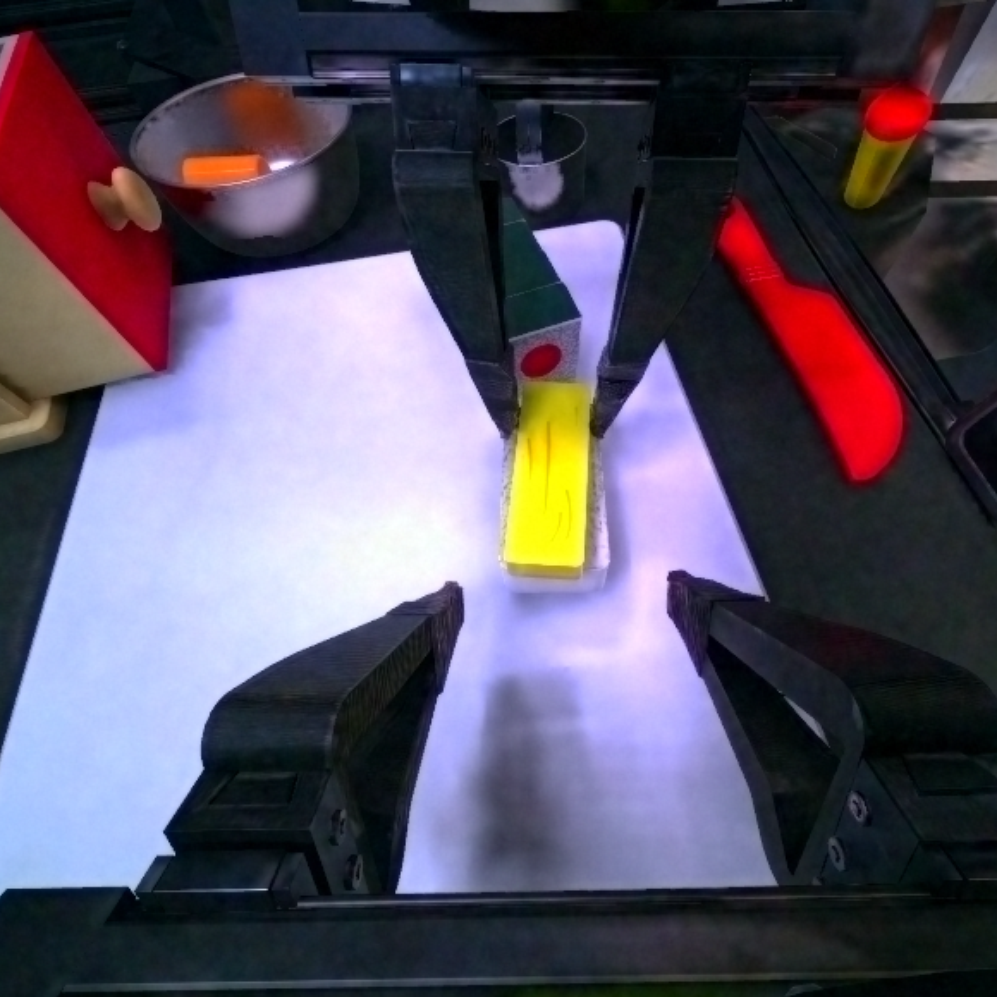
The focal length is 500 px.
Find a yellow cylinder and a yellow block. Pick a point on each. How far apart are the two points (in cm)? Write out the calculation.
Yellow cylinder: pixel (886, 134), depth ≈ 48.9 cm
Yellow block: pixel (540, 434), depth ≈ 17.6 cm
Gap across the image ≈ 50.0 cm
Depth gap = 48.9 − 17.6 = 31.3 cm
Straight-line distance = √(gap across the image² + depth gap²) = √(50.0² + 31.3²) = 59.0 cm
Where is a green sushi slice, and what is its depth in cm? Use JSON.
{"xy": [519, 279], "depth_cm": 21.2}
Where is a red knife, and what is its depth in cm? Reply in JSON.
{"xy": [867, 422], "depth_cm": 22.2}
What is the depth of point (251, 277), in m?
0.28
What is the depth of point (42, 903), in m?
0.06
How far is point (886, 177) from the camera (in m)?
0.54
